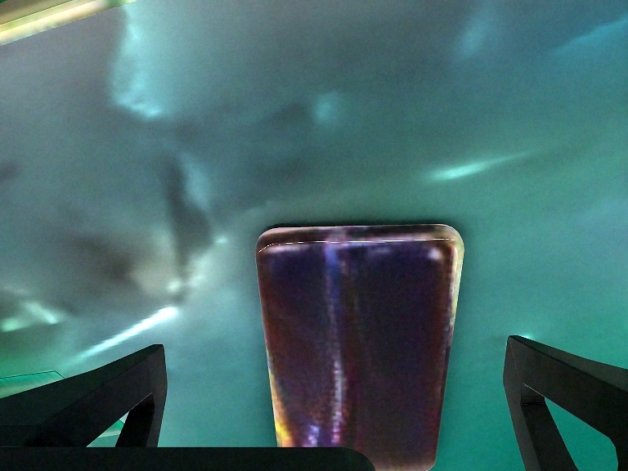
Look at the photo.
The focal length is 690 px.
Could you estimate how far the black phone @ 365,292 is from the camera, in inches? 9.5
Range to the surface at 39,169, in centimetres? 22.0
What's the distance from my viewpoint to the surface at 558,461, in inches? 6.1
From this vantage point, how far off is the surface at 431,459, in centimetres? 30.7
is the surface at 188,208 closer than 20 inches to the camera yes
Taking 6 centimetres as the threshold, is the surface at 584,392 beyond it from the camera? yes
